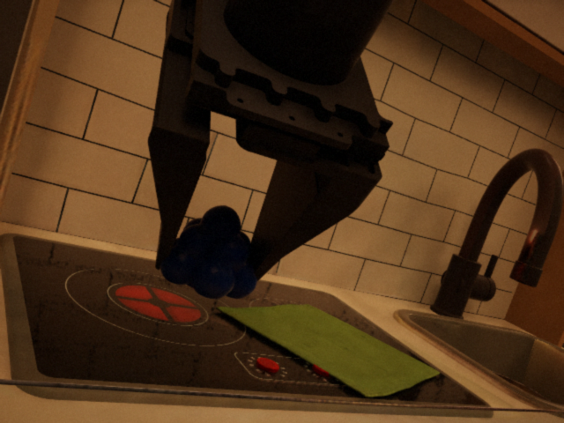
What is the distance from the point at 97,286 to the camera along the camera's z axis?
1.053ft

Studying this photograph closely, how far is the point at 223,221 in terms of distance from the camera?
0.818 ft

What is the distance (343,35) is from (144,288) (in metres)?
0.21

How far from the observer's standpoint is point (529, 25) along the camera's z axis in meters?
0.53

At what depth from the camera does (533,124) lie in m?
0.64

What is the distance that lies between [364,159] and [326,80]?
0.03 meters

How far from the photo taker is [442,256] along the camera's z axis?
622mm

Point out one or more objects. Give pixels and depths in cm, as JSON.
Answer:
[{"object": "green cloth", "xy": [283, 326], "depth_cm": 35.5}, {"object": "blue berry", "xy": [211, 272], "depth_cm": 24.0}, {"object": "tap lever", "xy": [492, 265], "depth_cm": 62.0}]

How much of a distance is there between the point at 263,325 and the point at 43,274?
131 mm

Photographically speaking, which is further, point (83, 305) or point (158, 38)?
point (158, 38)

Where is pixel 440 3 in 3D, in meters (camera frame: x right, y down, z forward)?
(0.145, -0.190, 0.509)

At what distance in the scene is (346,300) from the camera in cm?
51.9

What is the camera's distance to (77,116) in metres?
0.40

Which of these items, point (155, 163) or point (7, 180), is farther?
point (7, 180)

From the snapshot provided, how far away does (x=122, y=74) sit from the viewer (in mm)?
410

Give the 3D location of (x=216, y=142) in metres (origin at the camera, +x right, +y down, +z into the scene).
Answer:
(-0.054, -0.057, 0.459)

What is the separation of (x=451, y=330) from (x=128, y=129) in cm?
37.2

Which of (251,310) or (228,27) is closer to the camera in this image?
(228,27)
